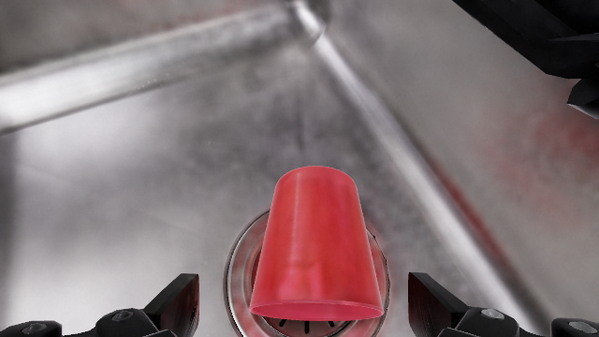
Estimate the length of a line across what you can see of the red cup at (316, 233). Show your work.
True span ≈ 10.7 cm
Opposite edges: (316, 165), (316, 321)
Span in the image = 321 − 165 = 156 px
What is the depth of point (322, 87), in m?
0.309
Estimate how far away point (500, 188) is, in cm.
19.2
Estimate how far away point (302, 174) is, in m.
0.199
